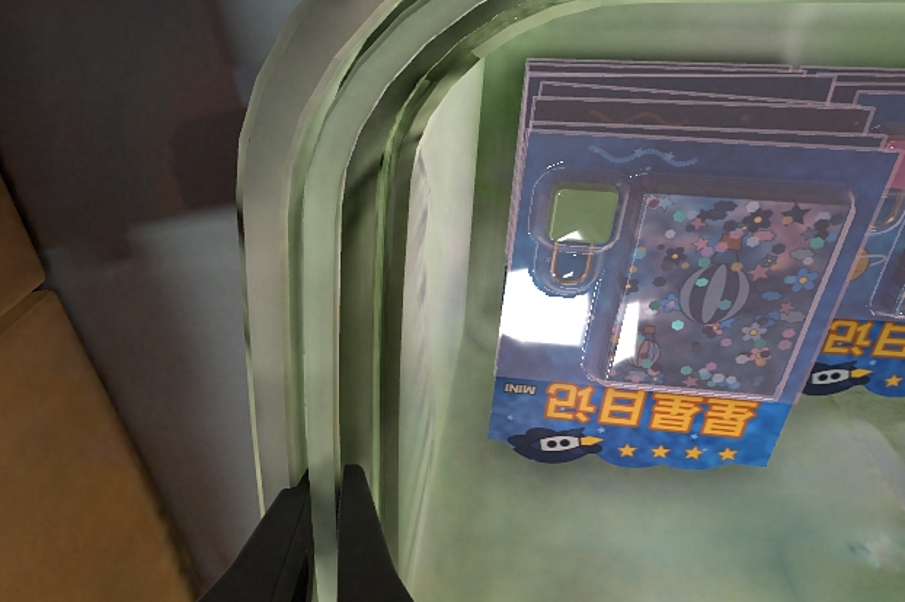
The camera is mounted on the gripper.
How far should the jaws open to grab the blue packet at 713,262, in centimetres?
9.8 cm, roughly.
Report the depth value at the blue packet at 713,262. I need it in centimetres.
Its depth is about 17.3 cm.
